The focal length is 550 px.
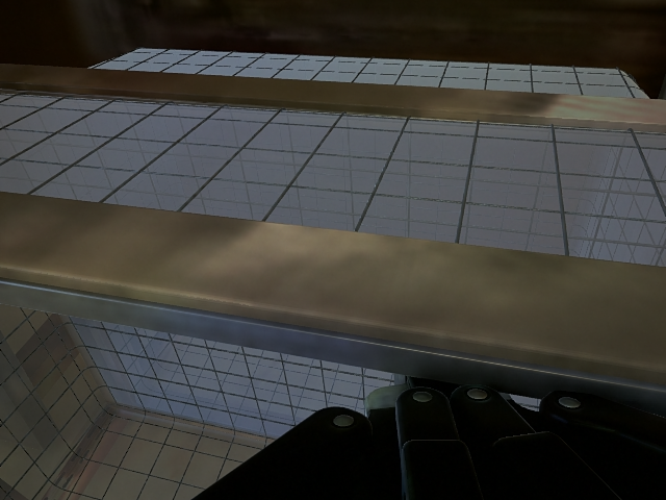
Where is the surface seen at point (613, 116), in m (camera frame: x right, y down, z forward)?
(0.163, -0.078, 0.321)

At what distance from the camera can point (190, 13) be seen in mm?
822

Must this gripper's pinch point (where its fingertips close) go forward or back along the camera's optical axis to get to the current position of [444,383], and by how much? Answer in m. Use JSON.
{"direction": "back", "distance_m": 0.036}

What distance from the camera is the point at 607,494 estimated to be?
0.279ft

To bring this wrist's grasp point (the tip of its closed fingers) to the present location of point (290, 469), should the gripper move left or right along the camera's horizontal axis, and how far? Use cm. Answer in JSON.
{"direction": "left", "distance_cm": 3.2}

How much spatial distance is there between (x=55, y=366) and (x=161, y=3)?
567 millimetres

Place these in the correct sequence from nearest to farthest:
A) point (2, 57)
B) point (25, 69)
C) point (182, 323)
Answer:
point (182, 323) → point (25, 69) → point (2, 57)

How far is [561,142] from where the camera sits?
0.25m

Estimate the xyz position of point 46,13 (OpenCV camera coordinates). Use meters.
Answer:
(-0.460, -0.380, 0.886)

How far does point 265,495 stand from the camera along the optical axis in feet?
0.31

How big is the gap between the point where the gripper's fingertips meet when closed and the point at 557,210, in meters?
0.08

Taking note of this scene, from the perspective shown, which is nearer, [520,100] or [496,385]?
[496,385]

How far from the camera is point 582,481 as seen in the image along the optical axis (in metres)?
0.09

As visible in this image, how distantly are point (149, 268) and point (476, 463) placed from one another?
0.10 m

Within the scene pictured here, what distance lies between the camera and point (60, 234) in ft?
0.54

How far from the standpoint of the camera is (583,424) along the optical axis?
0.367ft

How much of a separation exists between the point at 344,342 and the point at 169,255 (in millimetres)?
57

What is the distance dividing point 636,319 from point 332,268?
7.3 centimetres

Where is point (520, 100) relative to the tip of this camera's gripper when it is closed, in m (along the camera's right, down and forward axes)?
(0.093, -0.128, 0.173)

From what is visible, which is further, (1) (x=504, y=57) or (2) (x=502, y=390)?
(1) (x=504, y=57)

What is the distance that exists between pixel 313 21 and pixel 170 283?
717mm

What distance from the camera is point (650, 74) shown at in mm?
709

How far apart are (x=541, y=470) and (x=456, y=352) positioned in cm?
3.9

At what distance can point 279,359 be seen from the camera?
461 millimetres

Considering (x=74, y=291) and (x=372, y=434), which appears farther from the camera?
(x=74, y=291)

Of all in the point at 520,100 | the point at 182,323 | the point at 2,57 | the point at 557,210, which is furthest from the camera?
the point at 2,57

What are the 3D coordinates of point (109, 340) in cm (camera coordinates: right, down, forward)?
(-20.8, 8.4, 51.4)
